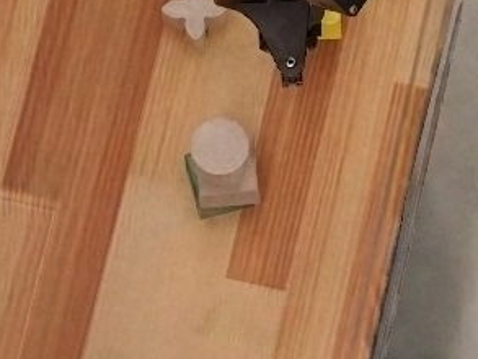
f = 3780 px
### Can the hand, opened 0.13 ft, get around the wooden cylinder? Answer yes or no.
Yes.

